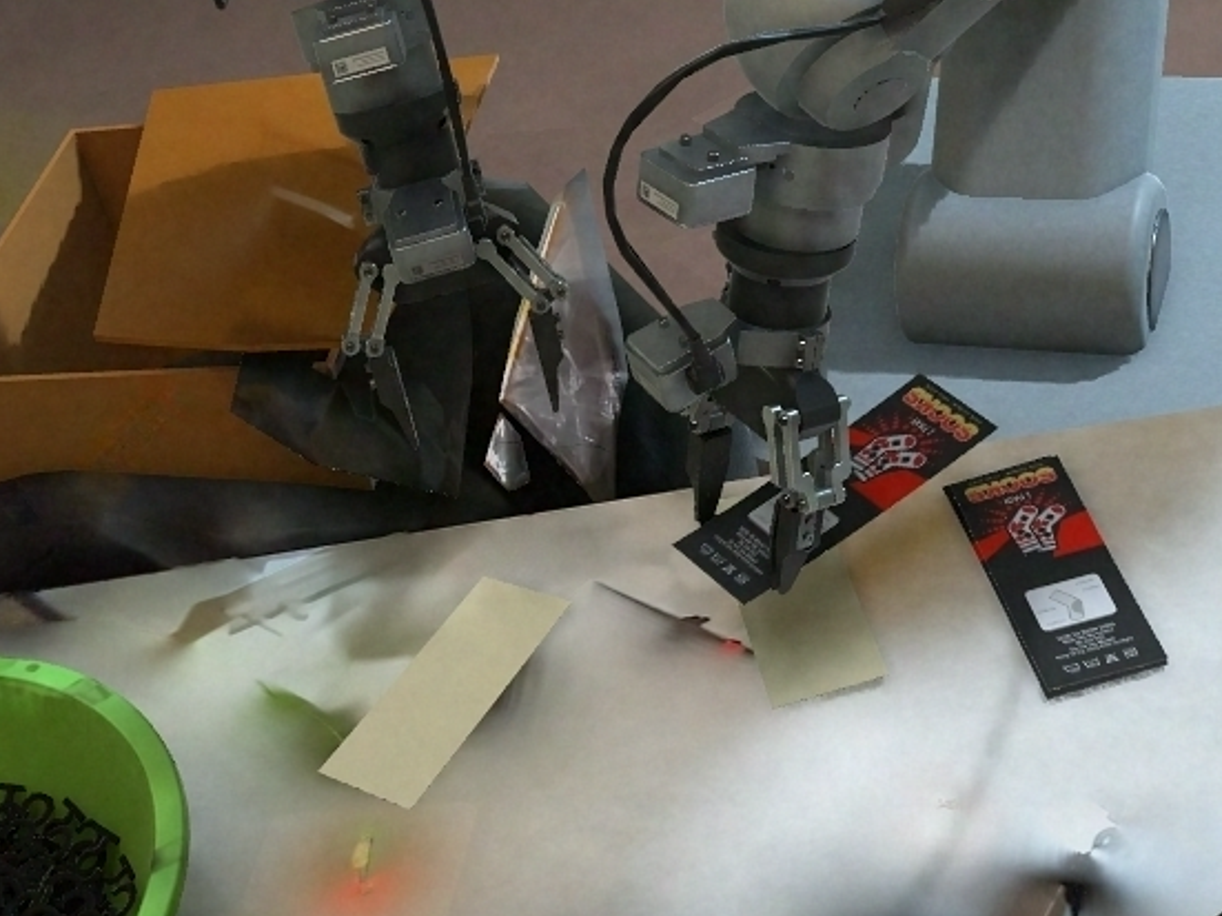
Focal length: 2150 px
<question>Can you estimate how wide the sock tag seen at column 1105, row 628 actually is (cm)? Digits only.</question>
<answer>6.6</answer>
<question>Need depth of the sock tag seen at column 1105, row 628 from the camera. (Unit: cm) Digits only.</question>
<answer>113.8</answer>
